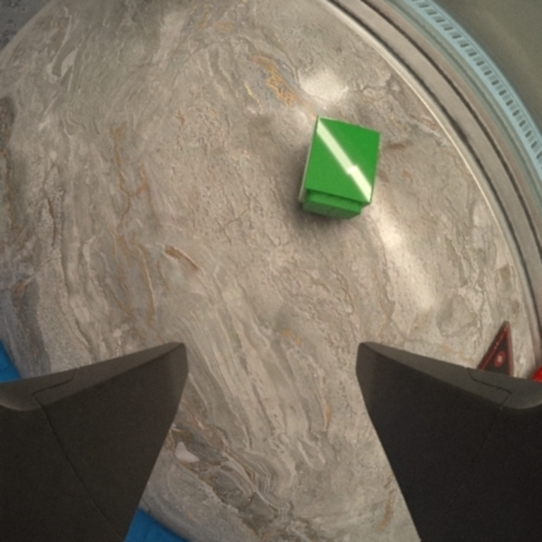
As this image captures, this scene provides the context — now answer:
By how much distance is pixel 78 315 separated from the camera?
155 millimetres

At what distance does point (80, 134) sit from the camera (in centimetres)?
14.6

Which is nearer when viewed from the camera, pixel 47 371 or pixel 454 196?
pixel 454 196

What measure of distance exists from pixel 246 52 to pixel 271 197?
11.1cm

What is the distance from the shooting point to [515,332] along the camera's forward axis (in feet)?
0.476

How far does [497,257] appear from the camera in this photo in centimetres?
14.2

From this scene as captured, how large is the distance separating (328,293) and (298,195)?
58mm

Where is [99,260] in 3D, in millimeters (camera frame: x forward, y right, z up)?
(152, -115, 7)

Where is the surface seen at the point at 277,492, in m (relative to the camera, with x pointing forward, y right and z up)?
(0.161, 0.005, -0.178)

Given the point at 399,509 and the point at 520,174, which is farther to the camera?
the point at 399,509

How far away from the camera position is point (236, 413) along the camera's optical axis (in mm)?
156

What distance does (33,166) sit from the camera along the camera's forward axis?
0.488 ft

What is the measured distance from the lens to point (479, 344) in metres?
0.147

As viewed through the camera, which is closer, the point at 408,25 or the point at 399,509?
the point at 408,25

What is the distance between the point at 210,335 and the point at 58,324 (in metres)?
0.131

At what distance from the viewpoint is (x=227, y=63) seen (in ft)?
0.457

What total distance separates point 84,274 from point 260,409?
15.1 centimetres

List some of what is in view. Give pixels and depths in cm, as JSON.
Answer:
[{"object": "green toy brick", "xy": [336, 168], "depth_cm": 11.0}]
